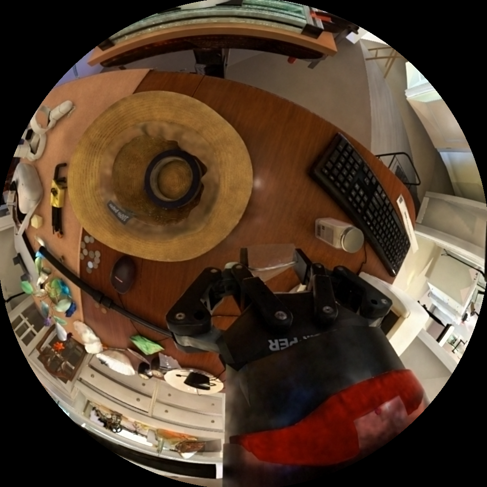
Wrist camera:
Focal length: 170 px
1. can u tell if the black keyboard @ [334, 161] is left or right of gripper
right
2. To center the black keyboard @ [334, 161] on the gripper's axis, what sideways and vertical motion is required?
162 mm right and 126 mm up
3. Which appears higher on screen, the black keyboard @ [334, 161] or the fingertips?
the black keyboard @ [334, 161]
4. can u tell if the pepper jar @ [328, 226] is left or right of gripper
right
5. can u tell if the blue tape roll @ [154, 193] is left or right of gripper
left
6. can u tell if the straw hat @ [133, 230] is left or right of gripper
left
